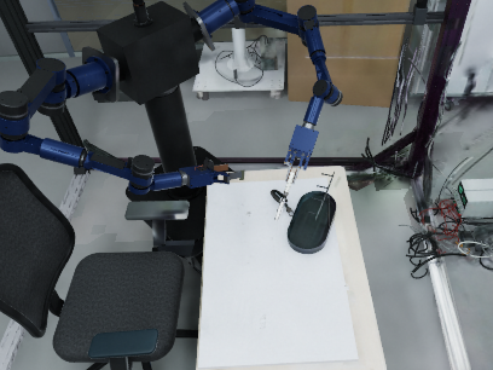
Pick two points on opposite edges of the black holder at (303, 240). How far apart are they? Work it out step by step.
True size ~ 16.3 cm
Opposite edges: (296, 205), (334, 218)
Size in pixels = sqrt((334 - 296)**2 + (218 - 205)**2) = 40 px
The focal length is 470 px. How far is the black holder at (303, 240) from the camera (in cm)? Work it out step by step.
Depth = focal length * true size / size in pixels = 470 * 16.3 / 40 = 191.5 cm
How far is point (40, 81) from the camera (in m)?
1.375
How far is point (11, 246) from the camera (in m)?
1.643
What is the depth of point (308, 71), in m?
3.191
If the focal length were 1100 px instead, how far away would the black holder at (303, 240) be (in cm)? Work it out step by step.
Depth = focal length * true size / size in pixels = 1100 * 16.3 / 40 = 448.2 cm
